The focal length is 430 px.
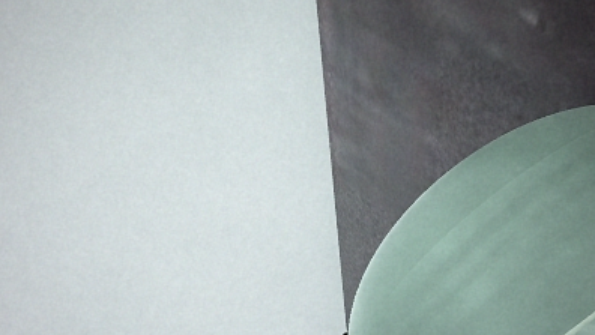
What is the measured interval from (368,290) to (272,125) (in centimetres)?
52.6

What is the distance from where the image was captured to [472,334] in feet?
0.23

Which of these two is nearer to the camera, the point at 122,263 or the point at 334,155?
the point at 122,263

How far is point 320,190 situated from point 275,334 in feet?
1.08

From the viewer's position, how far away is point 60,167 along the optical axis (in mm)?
497

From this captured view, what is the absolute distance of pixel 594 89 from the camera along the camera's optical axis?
0.29 metres

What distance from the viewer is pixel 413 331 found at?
8.2cm

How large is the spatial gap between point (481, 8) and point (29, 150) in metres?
0.46

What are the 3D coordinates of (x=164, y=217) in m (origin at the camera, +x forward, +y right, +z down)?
(0.594, -0.178, 0.068)

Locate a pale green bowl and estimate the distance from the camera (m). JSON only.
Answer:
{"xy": [538, 307], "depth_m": 0.065}

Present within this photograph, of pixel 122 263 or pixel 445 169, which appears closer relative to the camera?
pixel 445 169

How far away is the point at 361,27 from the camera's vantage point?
49.3cm

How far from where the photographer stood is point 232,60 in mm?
542

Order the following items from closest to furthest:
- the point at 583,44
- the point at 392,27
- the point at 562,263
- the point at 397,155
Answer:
the point at 562,263 < the point at 583,44 < the point at 392,27 < the point at 397,155

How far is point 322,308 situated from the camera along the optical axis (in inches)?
35.29

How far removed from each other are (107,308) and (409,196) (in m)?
0.45

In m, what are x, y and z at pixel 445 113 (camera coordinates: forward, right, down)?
(0.425, 0.150, -0.054)

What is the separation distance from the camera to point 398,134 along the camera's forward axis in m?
0.51
